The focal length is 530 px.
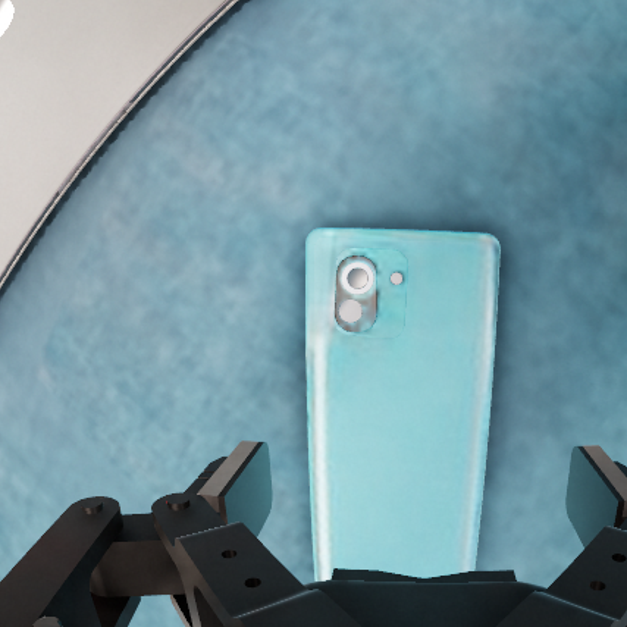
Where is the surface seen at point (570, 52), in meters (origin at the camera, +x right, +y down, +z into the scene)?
(0.102, -0.111, 0.185)

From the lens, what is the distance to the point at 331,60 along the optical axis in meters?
0.205

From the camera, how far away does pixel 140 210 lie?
227mm

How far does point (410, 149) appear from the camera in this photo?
7.97 inches

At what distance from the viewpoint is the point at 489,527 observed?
0.213 meters

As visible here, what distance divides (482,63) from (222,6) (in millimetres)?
111

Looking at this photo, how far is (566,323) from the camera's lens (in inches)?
7.77

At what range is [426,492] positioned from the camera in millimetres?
208

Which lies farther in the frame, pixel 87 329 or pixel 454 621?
pixel 87 329

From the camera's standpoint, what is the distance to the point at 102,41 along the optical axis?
0.681ft

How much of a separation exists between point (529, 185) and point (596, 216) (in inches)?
1.21

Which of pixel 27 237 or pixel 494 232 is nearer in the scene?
pixel 494 232

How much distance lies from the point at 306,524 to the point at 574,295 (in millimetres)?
154

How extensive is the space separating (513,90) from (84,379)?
0.758 ft

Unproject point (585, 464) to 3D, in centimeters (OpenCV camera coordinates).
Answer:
(6.8, 3.9, 11.9)

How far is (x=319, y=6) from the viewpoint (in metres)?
0.203

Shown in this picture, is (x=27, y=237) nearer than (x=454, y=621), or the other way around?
(x=454, y=621)
